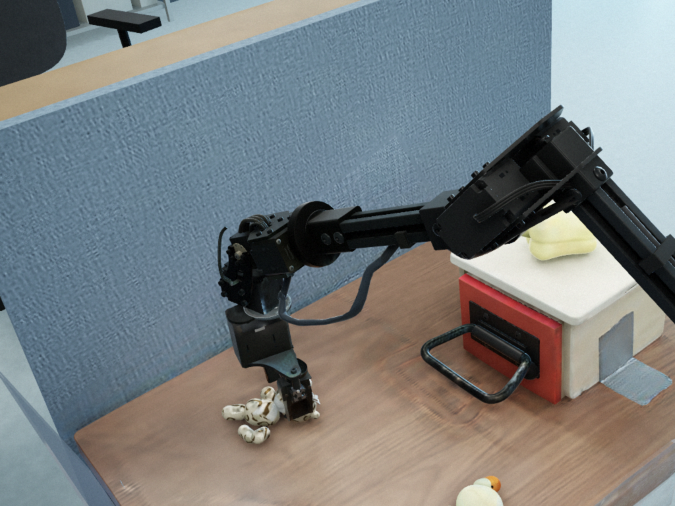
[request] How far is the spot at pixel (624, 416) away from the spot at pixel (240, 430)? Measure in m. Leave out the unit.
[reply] 0.338
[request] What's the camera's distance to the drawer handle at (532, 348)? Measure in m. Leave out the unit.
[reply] 0.707
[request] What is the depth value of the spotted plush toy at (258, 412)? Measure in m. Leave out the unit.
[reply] 0.733
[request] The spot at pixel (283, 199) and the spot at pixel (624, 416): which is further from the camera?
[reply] spot at pixel (283, 199)
